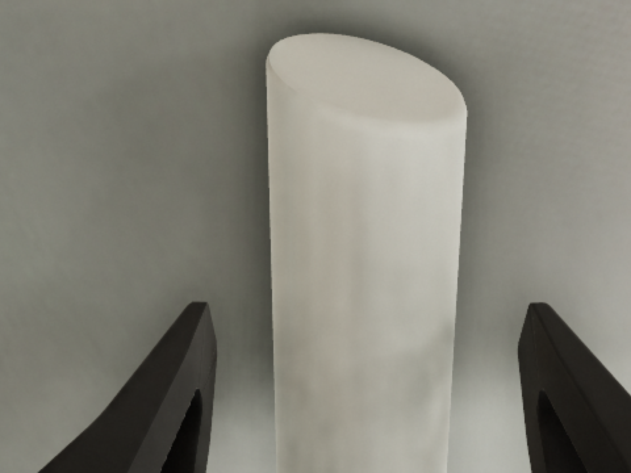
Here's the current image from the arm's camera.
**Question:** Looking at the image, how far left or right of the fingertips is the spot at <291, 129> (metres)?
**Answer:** Should be 0.013 metres to the left.

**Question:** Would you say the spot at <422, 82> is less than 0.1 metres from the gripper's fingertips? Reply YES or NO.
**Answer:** YES

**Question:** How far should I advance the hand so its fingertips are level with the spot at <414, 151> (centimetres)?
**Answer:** I'd say 0.5 centimetres.

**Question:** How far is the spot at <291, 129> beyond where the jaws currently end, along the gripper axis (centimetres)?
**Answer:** 1.0 centimetres along the approach axis.

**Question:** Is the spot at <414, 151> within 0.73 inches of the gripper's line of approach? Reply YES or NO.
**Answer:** NO

